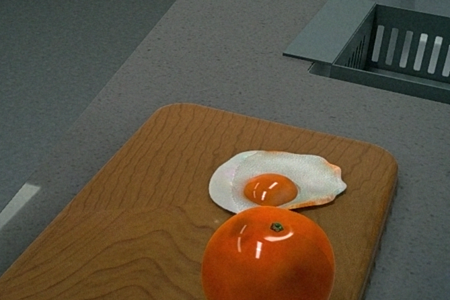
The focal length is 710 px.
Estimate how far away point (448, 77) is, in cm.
90.6
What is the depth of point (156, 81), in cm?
71.0
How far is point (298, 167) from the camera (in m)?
0.56
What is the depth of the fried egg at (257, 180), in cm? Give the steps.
Real span ≈ 10.3 cm
Edge pixels: (209, 185), (340, 174)
Span in pixels = sqrt((340 - 209)^2 + (185 - 174)^2) = 131 px
Depth = focal length * real span / span in pixels = 710 * 10.3 / 131 = 55.8 cm
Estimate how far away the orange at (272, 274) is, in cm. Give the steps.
Real span ≈ 7.2 cm
Edge pixels: (203, 257), (332, 290)
Span in pixels = sqrt((332 - 203)^2 + (290 - 257)^2) = 133 px
Depth = focal length * real span / span in pixels = 710 * 7.2 / 133 = 38.4 cm
